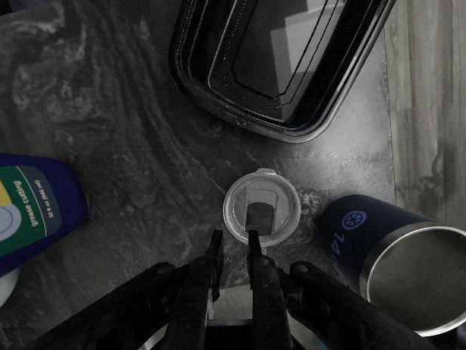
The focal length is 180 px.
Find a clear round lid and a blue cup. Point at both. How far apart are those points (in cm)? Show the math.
Clear round lid: pixel (267, 212), depth ≈ 21.8 cm
Blue cup: pixel (445, 272), depth ≈ 15.9 cm
Difference across the image ≈ 15.0 cm
Depth difference = 21.8 - 15.9 = 5.9 cm
Straight-line distance = √(difference across the image² + depth difference²) = √(15.0² + 5.9²) = 16.1 cm
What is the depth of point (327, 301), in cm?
7.7
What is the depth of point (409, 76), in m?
1.003
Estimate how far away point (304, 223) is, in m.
0.231
